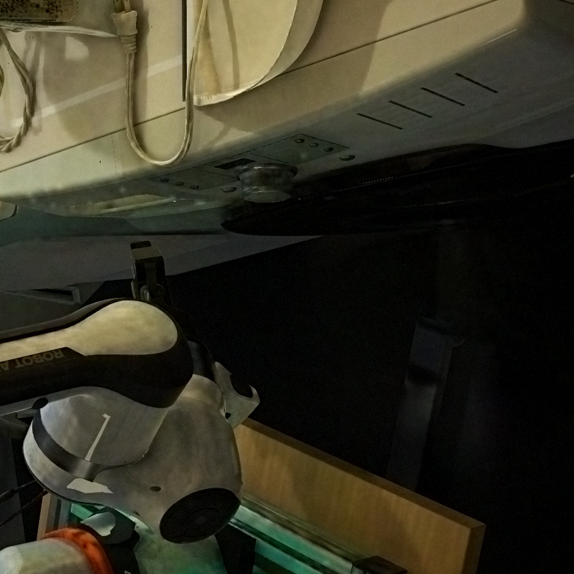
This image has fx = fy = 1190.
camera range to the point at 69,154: 3.9 feet.
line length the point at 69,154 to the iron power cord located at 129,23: 0.5 feet.
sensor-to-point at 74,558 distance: 3.7 feet.
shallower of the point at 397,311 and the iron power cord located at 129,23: The iron power cord located at 129,23.
